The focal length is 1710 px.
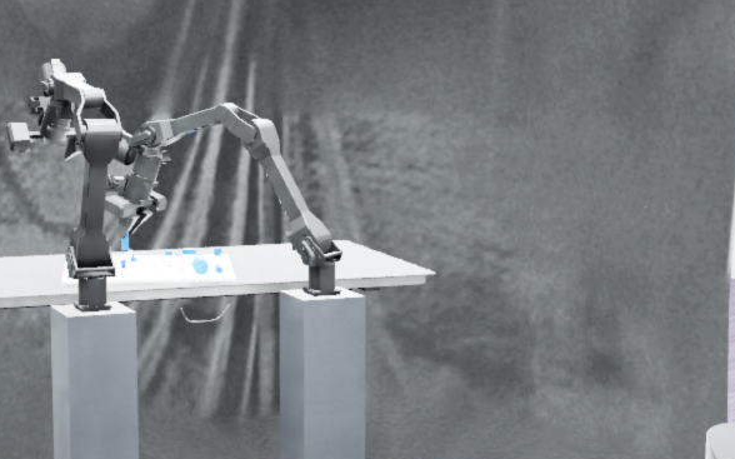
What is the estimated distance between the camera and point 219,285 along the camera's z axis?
3708mm

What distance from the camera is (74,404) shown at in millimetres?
3351

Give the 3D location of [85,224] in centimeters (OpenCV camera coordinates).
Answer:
(-55.9, -1.0, 336.8)

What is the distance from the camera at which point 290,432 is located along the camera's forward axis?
3.635 metres

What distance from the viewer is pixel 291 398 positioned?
3618 millimetres

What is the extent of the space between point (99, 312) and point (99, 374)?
12.5 cm

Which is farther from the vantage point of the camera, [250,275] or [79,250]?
[250,275]

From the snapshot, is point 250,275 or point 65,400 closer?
point 65,400

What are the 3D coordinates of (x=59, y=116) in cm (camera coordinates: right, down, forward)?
(-63.7, -23.3, 352.0)

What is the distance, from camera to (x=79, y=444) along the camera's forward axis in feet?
11.039

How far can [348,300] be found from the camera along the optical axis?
3569 mm

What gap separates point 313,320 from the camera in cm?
354.2

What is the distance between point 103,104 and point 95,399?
58.4 cm

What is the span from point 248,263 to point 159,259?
211 mm

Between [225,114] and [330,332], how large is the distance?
0.518 meters

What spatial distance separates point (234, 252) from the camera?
166.66 inches

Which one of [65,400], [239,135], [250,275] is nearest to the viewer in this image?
[65,400]

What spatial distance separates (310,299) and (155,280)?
39.9cm

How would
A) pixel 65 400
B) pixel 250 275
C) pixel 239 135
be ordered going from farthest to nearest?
pixel 250 275 > pixel 239 135 > pixel 65 400

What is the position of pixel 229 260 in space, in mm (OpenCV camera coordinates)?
(-319, 72, 3929)

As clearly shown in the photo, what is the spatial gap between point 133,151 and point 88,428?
69.3 centimetres

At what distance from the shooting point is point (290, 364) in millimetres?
3615
